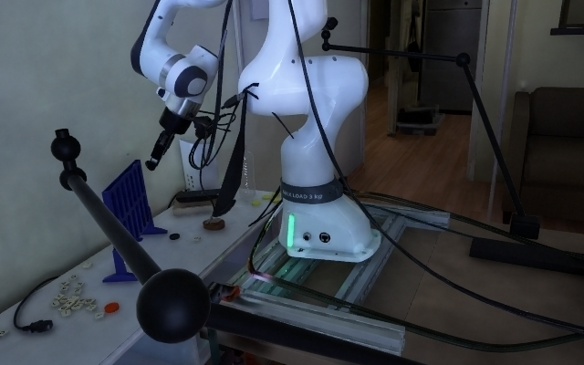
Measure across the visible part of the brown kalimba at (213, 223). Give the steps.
Actual size ≈ 7.3 cm
Opposite edges: (202, 223), (225, 223)
Size in the image = 225 - 202 = 23 px
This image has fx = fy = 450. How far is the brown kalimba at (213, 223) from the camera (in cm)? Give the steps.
Depth = focal length × actual size / size in the image = 450 × 7.3 / 23 = 142.8 cm
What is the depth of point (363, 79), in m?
0.86
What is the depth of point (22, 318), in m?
1.04
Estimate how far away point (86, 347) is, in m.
0.94
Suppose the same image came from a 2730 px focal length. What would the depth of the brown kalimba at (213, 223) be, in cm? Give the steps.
Depth = focal length × actual size / size in the image = 2730 × 7.3 / 23 = 866.5 cm
